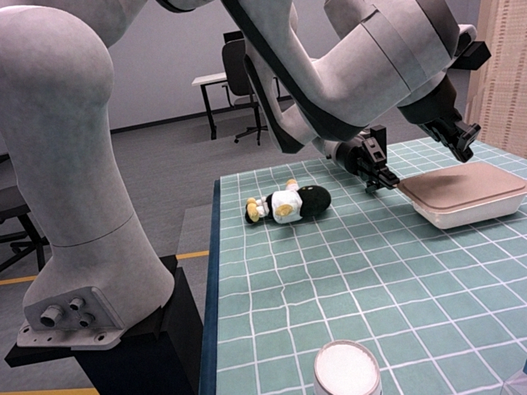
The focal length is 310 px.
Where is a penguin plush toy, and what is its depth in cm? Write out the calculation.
Position in the image: (289, 200)
Edge pixels: (245, 212), (328, 191)
Span in pixels = √((328 − 245)² + (212 − 191)²) = 86 px
Physical span ≈ 17.0 cm
Distance = focal length × physical span / span in pixels = 310 × 17.0 / 86 = 61.3 cm
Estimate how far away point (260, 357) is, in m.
0.376
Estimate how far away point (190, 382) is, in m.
0.495
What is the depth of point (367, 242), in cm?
53.6
